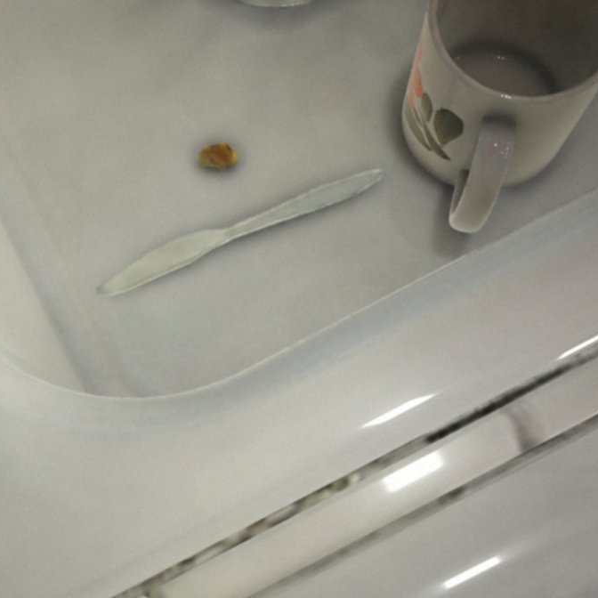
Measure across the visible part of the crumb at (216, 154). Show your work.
True size ≈ 1.9 cm
Opposite edges: (201, 150), (236, 159)
Apparent size = √((236 - 201)² + (159 - 150)²) = 36 px
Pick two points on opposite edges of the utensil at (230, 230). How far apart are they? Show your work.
True size ≈ 16.0 cm
Opposite edges: (97, 286), (379, 168)
Apparent size = √((379 - 97)² + (286 - 168)²) = 306 px
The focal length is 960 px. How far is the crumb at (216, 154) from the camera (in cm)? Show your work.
Depth = focal length × true size / apparent size = 960 × 1.9 / 36 = 50.7 cm
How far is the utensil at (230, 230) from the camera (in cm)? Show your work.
Depth = focal length × true size / apparent size = 960 × 16.0 / 306 = 50.2 cm
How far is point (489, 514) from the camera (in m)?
0.256
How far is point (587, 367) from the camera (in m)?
0.263
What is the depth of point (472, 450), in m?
0.261
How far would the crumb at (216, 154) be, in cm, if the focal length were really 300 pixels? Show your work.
Depth = focal length × true size / apparent size = 300 × 1.9 / 36 = 15.8 cm
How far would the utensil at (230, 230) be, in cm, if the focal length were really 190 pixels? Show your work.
Depth = focal length × true size / apparent size = 190 × 16.0 / 306 = 9.9 cm
